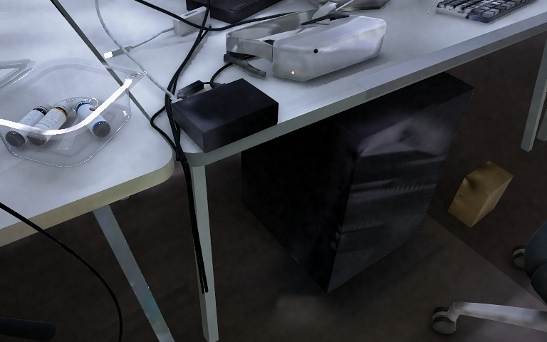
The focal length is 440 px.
Does the gap between the lens and point column 284, row 99 exceed 40 centimetres? Answer: yes
The headset @ column 366, row 40 further away than the power brick @ column 214, row 118? Answer: yes
How much distance separates the camera from point column 332, row 91? Answer: ~72.8 centimetres
What's the distance from my viewpoint to point column 7, row 282? Answer: ~125.0 centimetres
What depth would a depth sensor at the camera report for point column 169, row 241? Answer: ~138.4 centimetres
Compute the depth of point column 384, row 144 in camera coordinates. Answer: ~95.9 centimetres
Can you tell if point column 441, row 98 is more than 250 centimetres away from the camera? Answer: no
